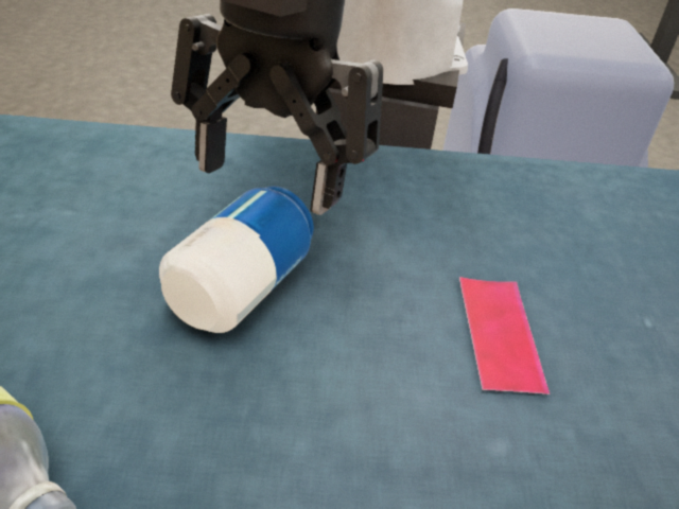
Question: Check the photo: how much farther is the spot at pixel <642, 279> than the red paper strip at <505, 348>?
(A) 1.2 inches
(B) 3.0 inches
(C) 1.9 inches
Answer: (B) 3.0 inches

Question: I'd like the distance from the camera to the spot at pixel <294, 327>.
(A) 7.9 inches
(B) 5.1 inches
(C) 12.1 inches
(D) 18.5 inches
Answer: (D) 18.5 inches

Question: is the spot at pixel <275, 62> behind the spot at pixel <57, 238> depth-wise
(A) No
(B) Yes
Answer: (A) No

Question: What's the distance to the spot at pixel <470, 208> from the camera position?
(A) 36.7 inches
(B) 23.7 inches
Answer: (B) 23.7 inches

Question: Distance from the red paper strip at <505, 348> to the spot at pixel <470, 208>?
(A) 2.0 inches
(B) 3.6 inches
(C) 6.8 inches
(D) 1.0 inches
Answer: (C) 6.8 inches

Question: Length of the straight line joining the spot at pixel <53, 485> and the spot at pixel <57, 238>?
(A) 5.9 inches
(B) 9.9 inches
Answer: (B) 9.9 inches

